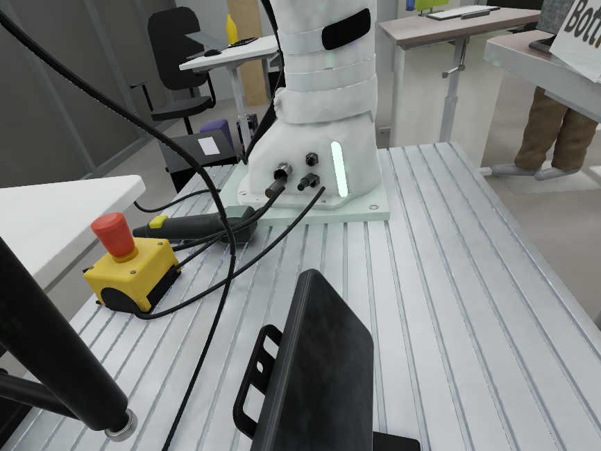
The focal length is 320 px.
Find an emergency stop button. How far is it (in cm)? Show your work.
Pixel: (127, 261)
Opposite edges: (103, 305), (142, 238)
Apparent size = √((142 − 103)² + (305 − 238)²) = 78 px
True size ≈ 8.8 cm
Depth = focal length × true size ÷ apparent size = 320 × 8.8 ÷ 78 = 36.1 cm
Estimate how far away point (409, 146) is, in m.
0.588
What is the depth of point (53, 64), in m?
0.124
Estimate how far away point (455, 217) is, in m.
0.394
